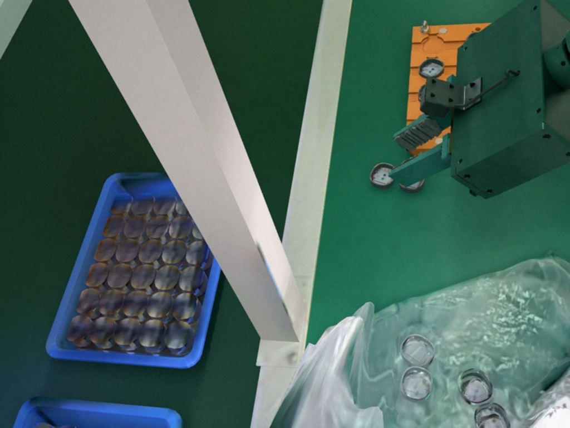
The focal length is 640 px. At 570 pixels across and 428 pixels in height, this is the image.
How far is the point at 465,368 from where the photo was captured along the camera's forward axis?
0.54 metres

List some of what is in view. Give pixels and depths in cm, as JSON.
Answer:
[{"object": "upright post", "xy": [139, 58], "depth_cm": 29.9}, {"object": "grey round component", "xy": [431, 67], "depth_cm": 72.3}, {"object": "blue tray", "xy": [57, 349], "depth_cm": 63.1}]

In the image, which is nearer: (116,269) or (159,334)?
(159,334)

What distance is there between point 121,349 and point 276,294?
232 mm

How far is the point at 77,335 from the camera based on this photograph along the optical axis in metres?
0.65

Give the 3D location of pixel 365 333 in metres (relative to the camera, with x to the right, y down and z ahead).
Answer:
(0.067, 0.099, 0.526)

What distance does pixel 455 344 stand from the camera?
0.55 meters

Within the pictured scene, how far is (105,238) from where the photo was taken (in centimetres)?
72.2

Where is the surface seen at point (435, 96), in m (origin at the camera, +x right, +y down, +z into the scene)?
(0.127, -0.099, 0.535)

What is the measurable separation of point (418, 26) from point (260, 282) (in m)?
0.43

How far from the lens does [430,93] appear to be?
536 mm

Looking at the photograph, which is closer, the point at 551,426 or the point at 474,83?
the point at 551,426

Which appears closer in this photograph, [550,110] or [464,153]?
[550,110]

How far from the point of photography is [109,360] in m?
0.61

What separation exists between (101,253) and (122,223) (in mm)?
42

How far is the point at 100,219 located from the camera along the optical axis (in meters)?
0.72

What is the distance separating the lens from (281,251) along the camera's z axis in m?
0.51

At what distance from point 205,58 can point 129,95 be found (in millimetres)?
45
